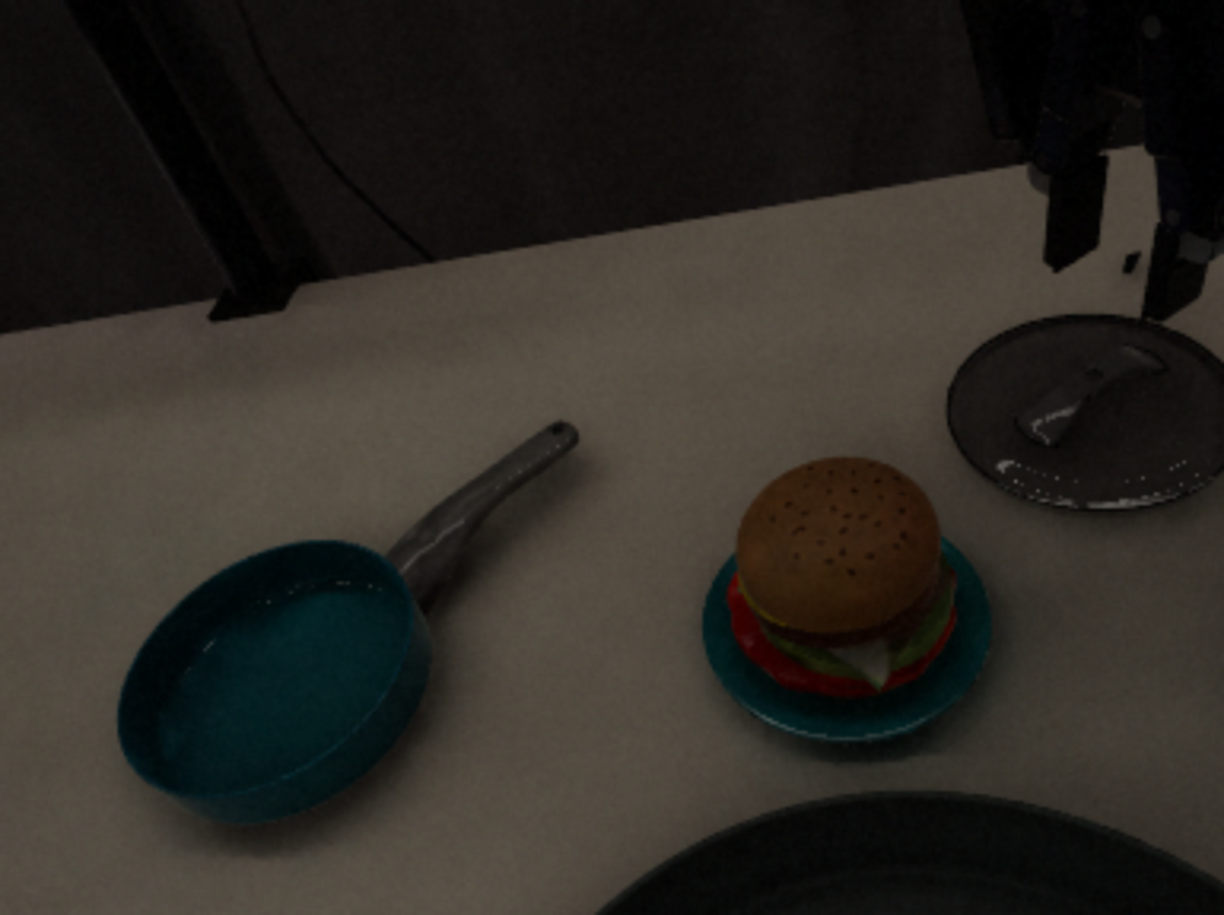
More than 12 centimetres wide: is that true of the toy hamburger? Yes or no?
No
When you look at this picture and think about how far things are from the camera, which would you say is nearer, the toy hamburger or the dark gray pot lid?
The toy hamburger
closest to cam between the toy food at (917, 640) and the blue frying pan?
The toy food
